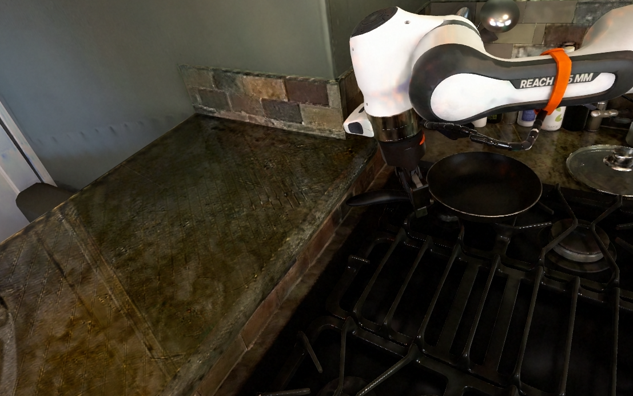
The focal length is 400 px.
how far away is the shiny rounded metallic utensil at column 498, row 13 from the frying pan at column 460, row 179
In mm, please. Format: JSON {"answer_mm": 412}
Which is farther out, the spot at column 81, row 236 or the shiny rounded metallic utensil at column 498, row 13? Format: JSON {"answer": "shiny rounded metallic utensil at column 498, row 13"}
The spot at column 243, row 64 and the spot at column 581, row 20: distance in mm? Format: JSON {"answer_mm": 768}
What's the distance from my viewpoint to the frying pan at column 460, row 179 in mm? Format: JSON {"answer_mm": 818}
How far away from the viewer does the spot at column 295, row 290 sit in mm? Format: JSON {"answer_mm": 734}
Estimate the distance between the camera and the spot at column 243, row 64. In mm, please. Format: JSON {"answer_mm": 826}
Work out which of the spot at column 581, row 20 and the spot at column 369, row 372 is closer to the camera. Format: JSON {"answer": "spot at column 369, row 372"}
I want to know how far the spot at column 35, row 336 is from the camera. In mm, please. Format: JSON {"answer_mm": 518}
